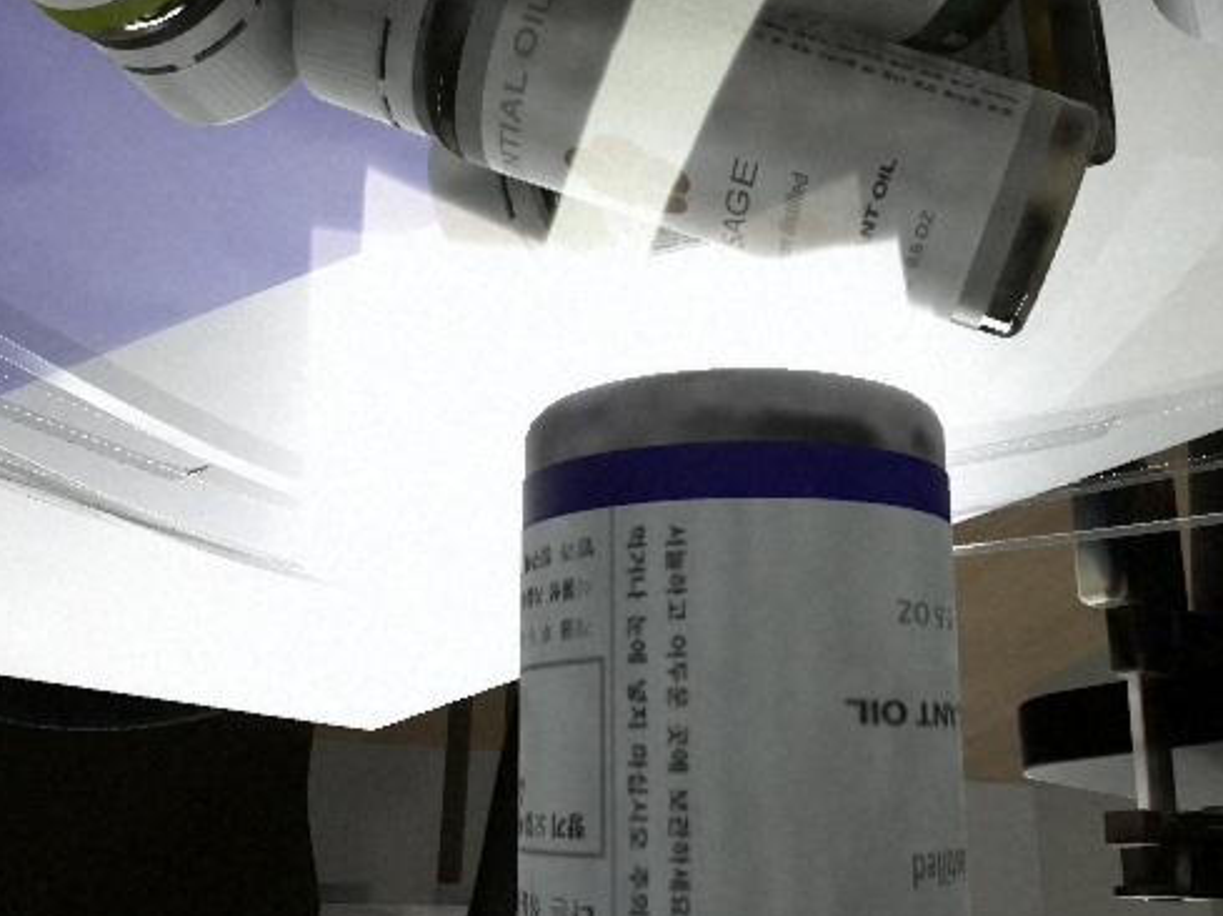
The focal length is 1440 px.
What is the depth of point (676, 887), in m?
0.066
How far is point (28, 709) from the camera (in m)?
1.357
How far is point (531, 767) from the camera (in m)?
0.073
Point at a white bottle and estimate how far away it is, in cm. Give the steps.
Location: (766, 529)
Edges: (520, 739), (962, 739)
Span in pixels = 962 − 520 = 442 px
Real span ≈ 2.2 cm
Depth = focal length × real span / span in pixels = 1440 × 2.2 / 442 = 7.2 cm
